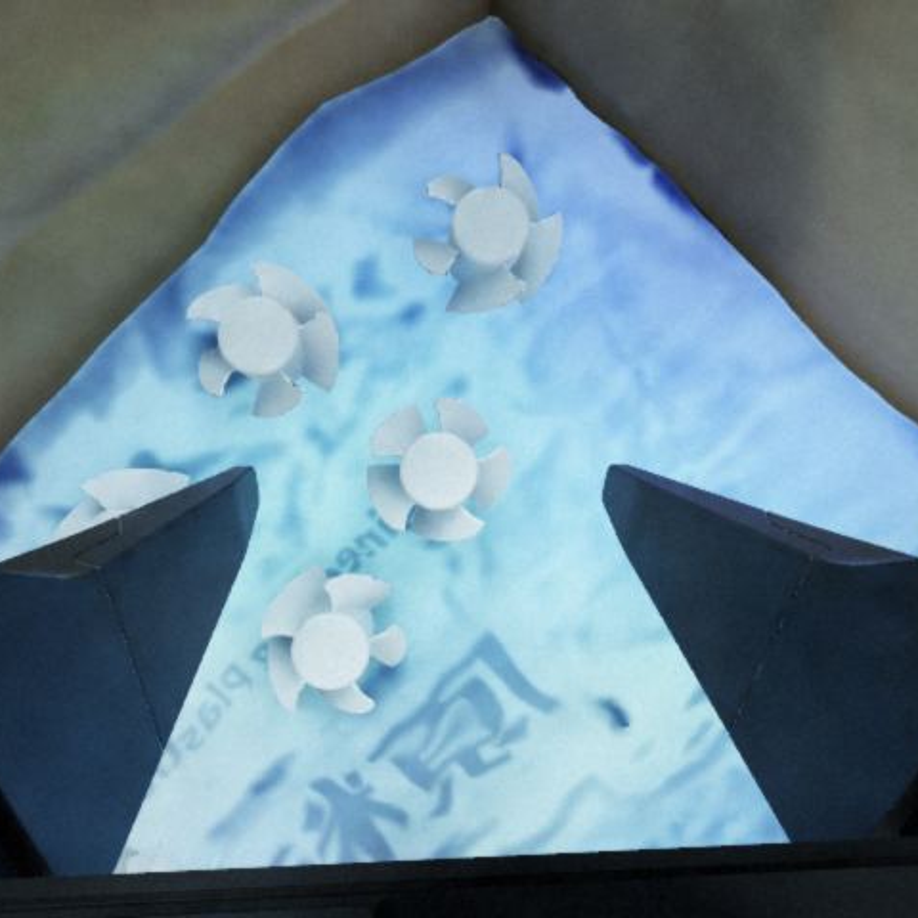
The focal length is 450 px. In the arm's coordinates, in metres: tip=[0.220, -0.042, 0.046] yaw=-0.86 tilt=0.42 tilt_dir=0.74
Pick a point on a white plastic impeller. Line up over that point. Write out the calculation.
White plastic impeller: at (450, 479)
Spot straight below the gripper: (428, 479)
Offset right in the image ≈ 0.006 m
Offset up in the image ≈ 0.000 m
Image right, in the arm's axes = (cos(yaw), sin(yaw)) = (cos(-0.86), sin(-0.86)) = (0.652, -0.758)
Image up, in the arm's axes = (-sin(yaw), cos(yaw)) = (0.758, 0.652)
Move = offset right · image right + offset up · image up = 0.006 · (0.652, -0.758) + 0.000 · (0.758, 0.652) = (0.004, -0.005) m
New position = tip + move = (0.220, -0.042) + (0.004, -0.005) = (0.224, -0.047) m
Length of the move = √(0.004² + (-0.005)²) = 0.006 m
Lined up to begin with (within 0.02 m)? 0.006 < 0.02, so yes
